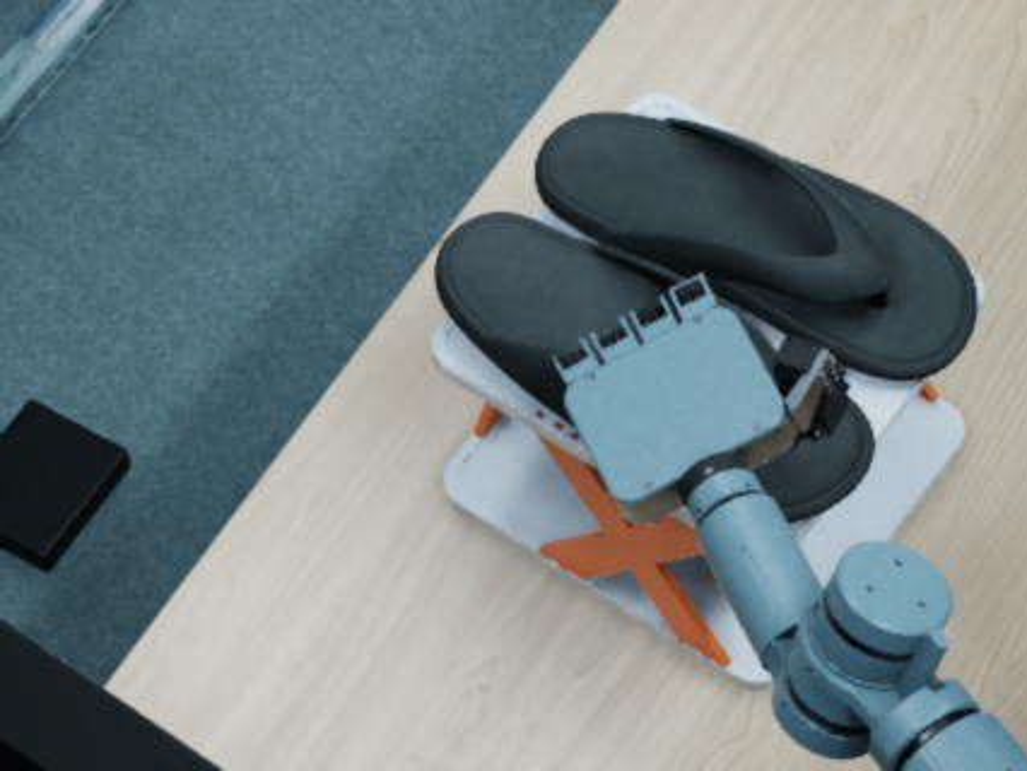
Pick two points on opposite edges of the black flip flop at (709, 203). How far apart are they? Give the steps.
Physical size ≈ 28.8 cm
Endpoints: (558, 127), (971, 335)
Size in the image = sqrt((971 - 558)^2 + (335 - 127)^2) = 462 px
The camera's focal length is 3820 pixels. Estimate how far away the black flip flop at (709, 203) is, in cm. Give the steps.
Distance = focal length * physical size / size in the image = 3820 * 28.8 / 462 = 238.1 cm
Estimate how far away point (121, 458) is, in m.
3.12
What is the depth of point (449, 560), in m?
2.42
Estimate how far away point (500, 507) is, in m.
2.42
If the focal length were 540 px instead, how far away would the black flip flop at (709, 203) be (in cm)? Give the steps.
Distance = focal length * physical size / size in the image = 540 * 28.8 / 462 = 33.7 cm
